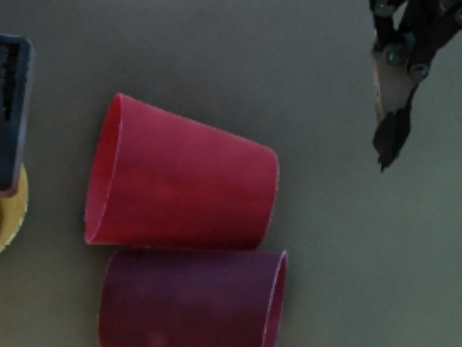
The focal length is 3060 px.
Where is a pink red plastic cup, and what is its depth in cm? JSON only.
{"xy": [198, 205], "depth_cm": 152.1}
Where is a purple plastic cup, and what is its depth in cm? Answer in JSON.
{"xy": [188, 312], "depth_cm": 151.1}
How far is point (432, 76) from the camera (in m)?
1.591
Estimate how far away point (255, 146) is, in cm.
154.2
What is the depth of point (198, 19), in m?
1.594
